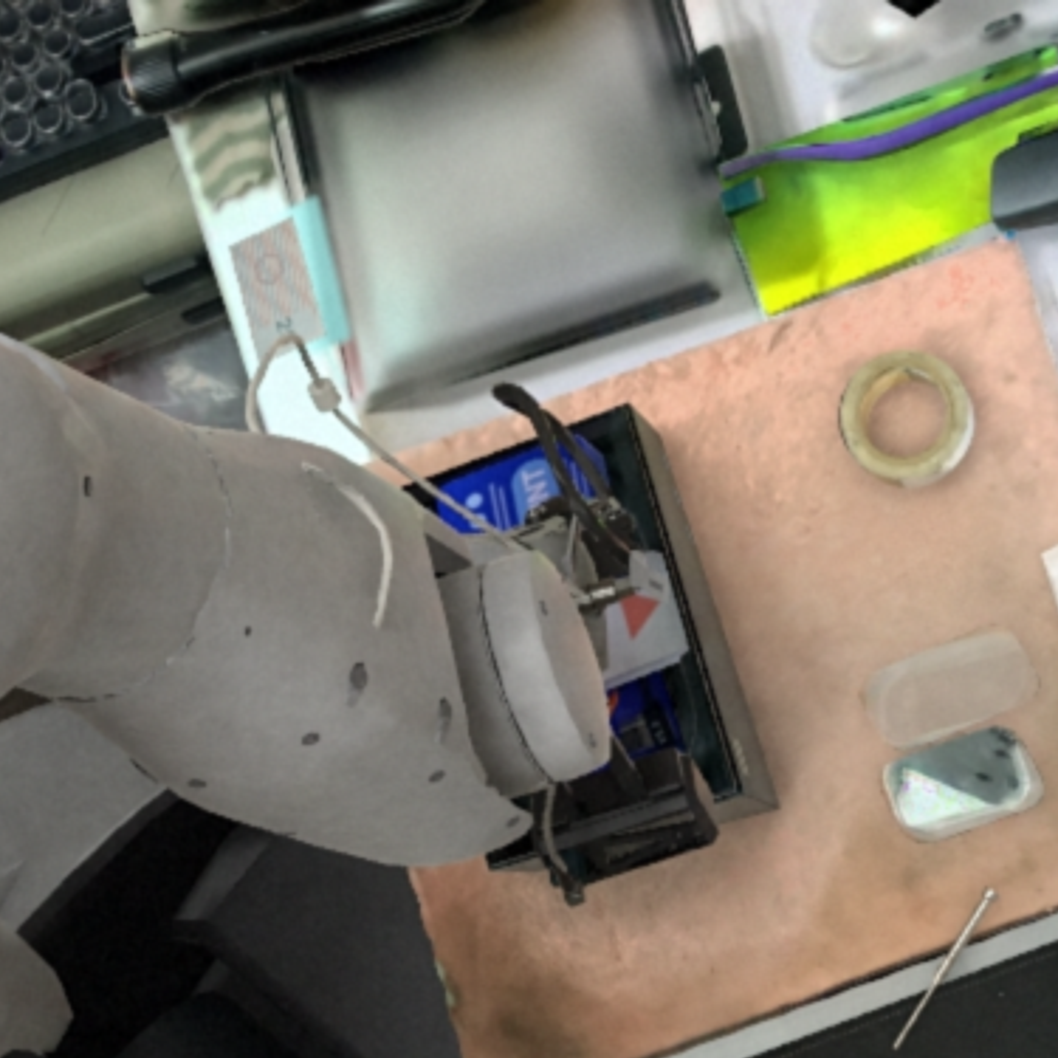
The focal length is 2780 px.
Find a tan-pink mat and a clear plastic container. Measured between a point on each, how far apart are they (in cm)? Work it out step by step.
Tan-pink mat: at (839, 537), depth ≈ 122.8 cm
Clear plastic container: at (938, 684), depth ≈ 120.7 cm
Offset across the image ≈ 7.7 cm
Depth offset = 122.8 − 120.7 = 2.1 cm
Total distance = √(offset across the image² + depth offset²) = √(7.7² + 2.1²) = 8.0 cm
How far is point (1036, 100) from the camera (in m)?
1.240
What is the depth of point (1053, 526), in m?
1.209
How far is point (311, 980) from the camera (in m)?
1.780
